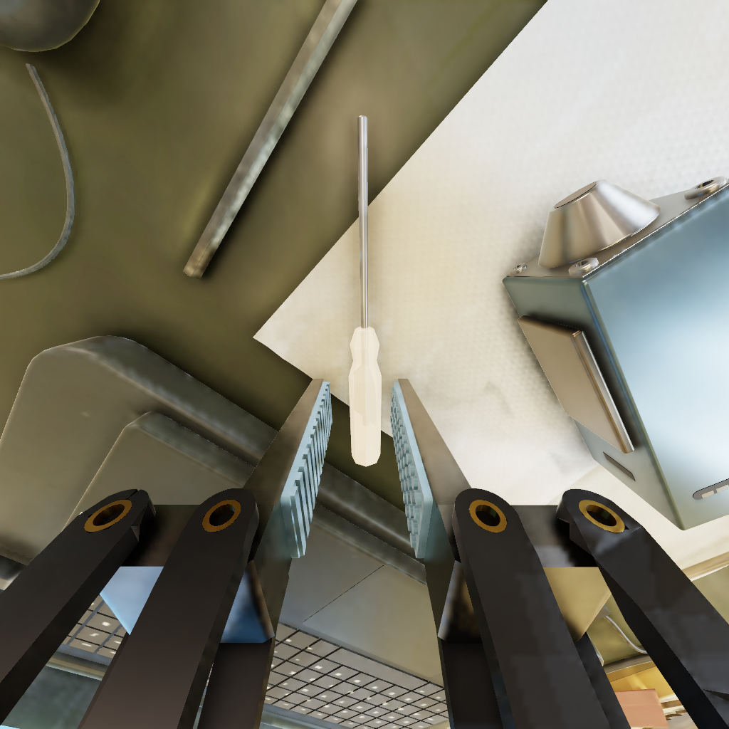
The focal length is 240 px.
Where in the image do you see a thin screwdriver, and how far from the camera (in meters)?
(365, 452), 0.122 meters

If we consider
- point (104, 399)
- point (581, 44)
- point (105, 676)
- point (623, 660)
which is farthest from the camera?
point (623, 660)

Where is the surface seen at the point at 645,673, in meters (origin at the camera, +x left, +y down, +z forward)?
(-0.308, 0.339, 0.259)

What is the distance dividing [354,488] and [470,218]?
0.152 meters

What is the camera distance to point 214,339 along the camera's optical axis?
4.61 inches

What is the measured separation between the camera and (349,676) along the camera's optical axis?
0.181 m

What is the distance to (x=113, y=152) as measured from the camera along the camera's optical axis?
90mm

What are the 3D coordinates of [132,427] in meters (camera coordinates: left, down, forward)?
(0.094, 0.025, 0.096)

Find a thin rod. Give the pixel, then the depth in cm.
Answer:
(324, 33), 7.4 cm

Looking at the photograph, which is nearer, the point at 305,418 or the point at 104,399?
the point at 305,418

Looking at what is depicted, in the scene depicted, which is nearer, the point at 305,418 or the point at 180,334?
the point at 305,418

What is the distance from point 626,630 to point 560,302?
367 millimetres

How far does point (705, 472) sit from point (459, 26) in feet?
0.586

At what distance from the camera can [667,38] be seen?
0.078 metres

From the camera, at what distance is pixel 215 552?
0.037m

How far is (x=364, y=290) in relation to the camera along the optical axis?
9.8 cm

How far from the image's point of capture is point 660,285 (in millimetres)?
64

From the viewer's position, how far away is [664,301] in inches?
2.60

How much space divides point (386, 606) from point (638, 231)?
0.212 m
